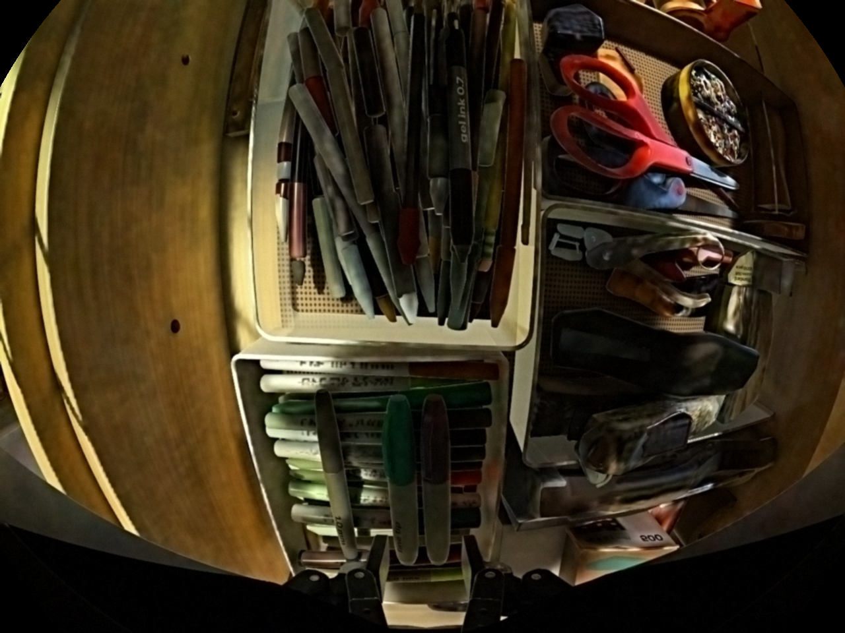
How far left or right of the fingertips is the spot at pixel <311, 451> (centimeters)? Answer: left: 7
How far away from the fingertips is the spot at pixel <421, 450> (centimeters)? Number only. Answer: 6
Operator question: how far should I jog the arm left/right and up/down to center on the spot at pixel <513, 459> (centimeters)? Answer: right: 6 and up: 4
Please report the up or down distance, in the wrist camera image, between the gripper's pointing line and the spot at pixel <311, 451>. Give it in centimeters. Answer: up: 5
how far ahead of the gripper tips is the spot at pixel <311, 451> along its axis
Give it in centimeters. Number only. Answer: 3
